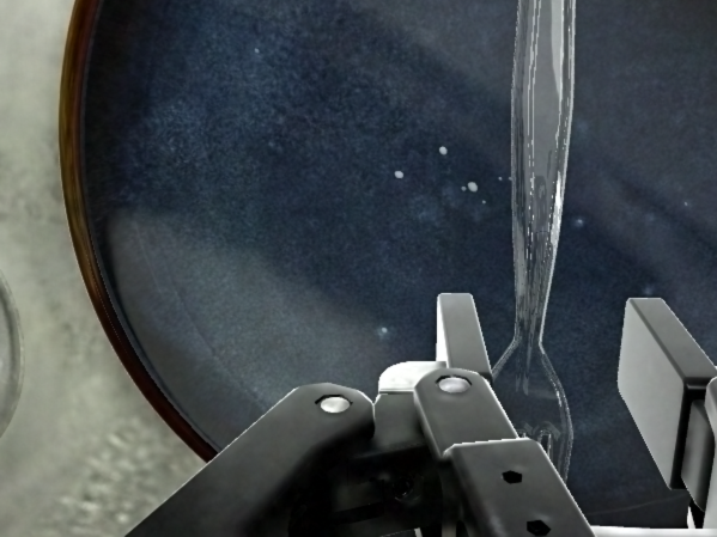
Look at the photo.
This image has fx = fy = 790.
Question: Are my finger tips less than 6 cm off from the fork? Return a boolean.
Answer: True

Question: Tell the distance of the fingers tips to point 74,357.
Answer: Approximately 14.3 cm

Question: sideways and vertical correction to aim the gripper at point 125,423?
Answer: Left 11.4 cm, down 5.5 cm

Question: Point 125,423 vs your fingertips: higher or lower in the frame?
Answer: Lower

